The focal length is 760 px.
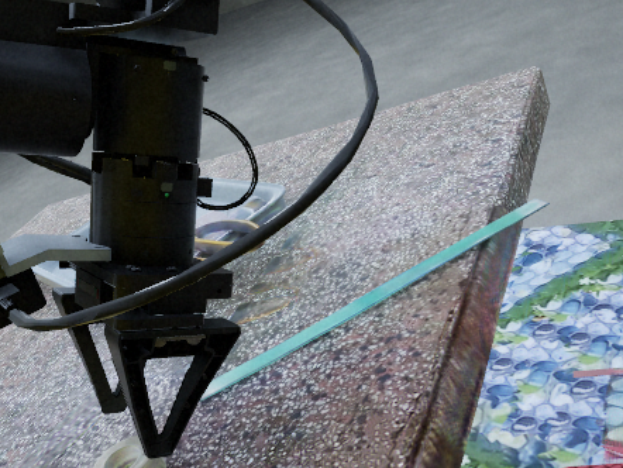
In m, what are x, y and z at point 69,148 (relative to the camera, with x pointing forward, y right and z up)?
(0.371, -0.119, 0.042)

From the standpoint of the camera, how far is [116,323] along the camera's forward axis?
354 millimetres

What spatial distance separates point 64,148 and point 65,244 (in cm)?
4.8

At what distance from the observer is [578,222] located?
64.57 inches

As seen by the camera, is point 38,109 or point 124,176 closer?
point 38,109

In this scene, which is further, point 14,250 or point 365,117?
point 14,250

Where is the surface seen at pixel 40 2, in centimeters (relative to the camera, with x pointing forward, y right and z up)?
(35.3, -12.5, 10.6)

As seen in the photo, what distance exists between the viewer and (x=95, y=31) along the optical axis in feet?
1.140

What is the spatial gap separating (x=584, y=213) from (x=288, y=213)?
1.496 m

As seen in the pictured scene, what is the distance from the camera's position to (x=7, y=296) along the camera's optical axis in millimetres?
348

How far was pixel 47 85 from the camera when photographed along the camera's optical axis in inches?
13.74

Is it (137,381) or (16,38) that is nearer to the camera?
(16,38)

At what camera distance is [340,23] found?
1.178 feet

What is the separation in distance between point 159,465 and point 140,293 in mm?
195

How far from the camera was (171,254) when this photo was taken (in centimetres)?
39.4

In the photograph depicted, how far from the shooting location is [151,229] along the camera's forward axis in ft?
1.269

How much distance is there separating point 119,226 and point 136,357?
6.8cm
